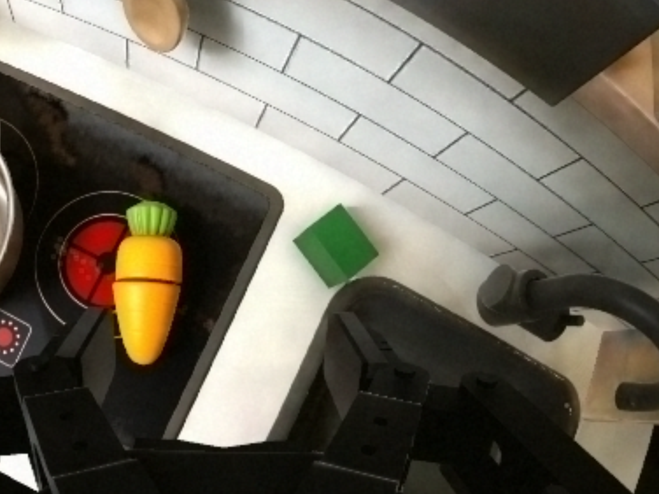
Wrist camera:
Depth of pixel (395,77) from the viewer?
Approximately 9.6in.
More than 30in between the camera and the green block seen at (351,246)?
no
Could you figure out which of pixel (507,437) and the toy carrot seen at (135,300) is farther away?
My answer is the toy carrot seen at (135,300).
